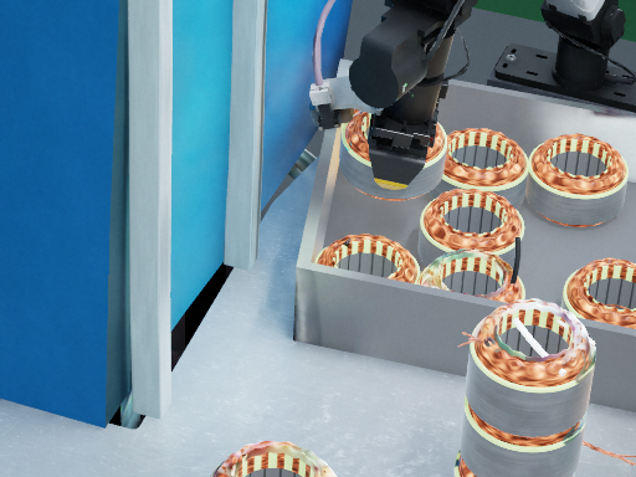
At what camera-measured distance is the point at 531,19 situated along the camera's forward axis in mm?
4001

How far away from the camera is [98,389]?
204.6cm

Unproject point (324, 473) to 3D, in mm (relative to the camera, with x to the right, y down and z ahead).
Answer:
(6, 192, 1704)

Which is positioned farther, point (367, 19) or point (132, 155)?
point (367, 19)

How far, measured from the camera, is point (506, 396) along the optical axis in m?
1.842

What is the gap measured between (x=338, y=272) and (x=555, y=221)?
332mm

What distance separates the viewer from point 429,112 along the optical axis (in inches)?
83.98

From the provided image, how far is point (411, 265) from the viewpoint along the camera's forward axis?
86.01 inches

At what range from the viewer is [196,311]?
2.419 meters

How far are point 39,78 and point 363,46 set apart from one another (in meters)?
0.337

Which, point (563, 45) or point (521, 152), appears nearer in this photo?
point (521, 152)

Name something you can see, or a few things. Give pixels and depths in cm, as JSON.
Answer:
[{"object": "stator", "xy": [562, 177], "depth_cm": 231.3}]

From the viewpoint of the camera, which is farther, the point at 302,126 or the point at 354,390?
the point at 302,126

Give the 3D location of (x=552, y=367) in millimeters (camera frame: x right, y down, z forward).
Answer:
(205, 112, 1828)

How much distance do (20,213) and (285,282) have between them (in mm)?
404

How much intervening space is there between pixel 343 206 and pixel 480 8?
1744 millimetres

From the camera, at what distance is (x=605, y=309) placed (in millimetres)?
2142

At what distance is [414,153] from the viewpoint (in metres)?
2.146
